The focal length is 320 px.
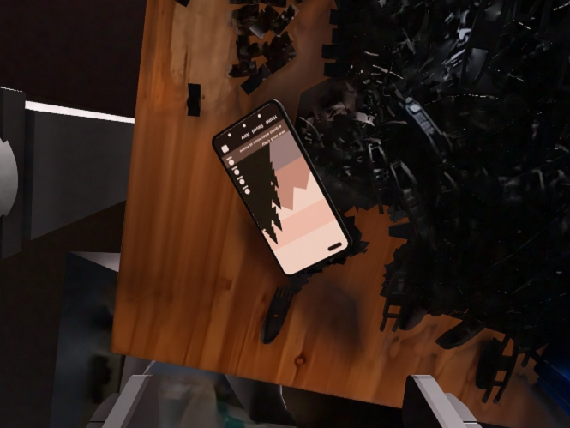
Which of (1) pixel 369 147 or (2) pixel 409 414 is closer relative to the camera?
(2) pixel 409 414

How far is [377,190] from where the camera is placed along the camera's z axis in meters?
0.319

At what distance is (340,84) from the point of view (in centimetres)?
31.7

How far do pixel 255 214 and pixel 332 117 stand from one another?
12.4 centimetres

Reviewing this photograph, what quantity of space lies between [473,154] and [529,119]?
47mm

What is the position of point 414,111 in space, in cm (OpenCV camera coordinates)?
(11.8, -9.4, 30.3)

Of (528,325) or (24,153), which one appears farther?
(528,325)

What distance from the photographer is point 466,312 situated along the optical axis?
376 millimetres

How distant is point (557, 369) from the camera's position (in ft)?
1.260

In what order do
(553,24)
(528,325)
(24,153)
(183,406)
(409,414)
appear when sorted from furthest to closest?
(183,406) > (528,325) > (24,153) > (553,24) > (409,414)

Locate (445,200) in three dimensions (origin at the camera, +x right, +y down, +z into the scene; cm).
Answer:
(14.8, -1.2, 30.6)

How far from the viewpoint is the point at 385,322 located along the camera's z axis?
0.371 meters

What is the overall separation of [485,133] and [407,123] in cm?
6.4

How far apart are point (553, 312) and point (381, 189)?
0.237 m

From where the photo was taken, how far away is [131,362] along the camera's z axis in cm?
70.9

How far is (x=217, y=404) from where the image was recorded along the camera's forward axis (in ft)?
1.981

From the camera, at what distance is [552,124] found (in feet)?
0.928

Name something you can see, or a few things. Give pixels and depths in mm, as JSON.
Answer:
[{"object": "black phone", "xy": [274, 143], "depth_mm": 313}]
